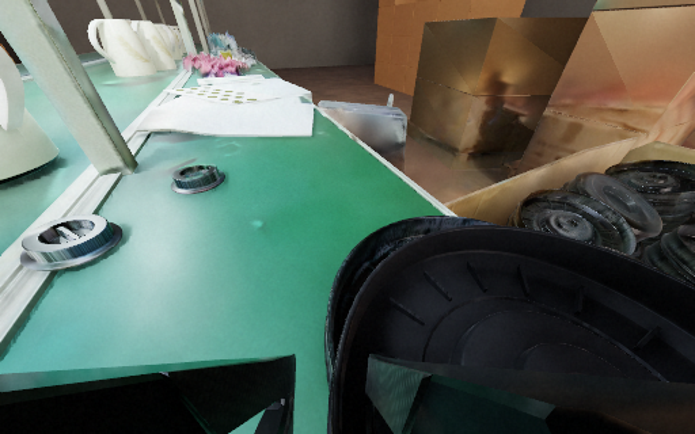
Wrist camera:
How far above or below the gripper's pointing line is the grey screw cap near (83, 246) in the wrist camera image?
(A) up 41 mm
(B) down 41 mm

(A)

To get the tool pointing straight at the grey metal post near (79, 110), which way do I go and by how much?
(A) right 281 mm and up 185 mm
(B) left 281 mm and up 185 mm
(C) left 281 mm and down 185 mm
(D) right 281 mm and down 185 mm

(B)

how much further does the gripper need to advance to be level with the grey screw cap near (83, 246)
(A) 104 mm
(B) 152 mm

(A)

